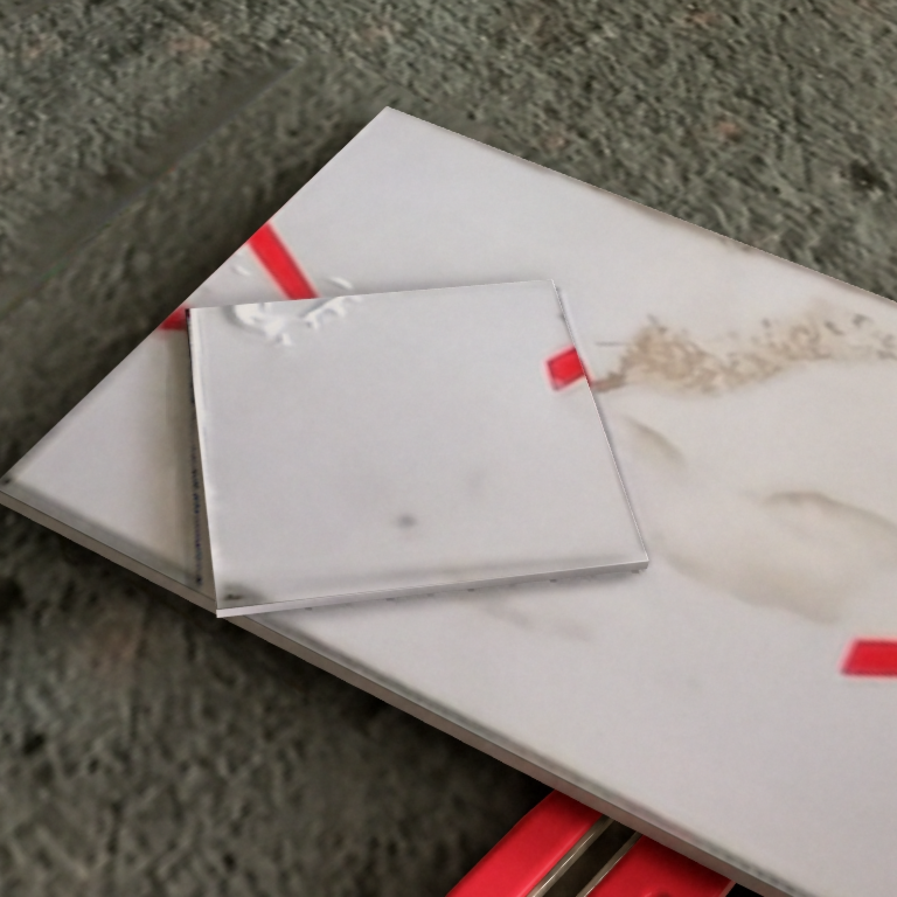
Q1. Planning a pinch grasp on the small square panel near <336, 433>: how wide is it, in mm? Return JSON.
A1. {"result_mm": 92}

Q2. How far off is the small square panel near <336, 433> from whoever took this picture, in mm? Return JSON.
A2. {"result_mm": 347}

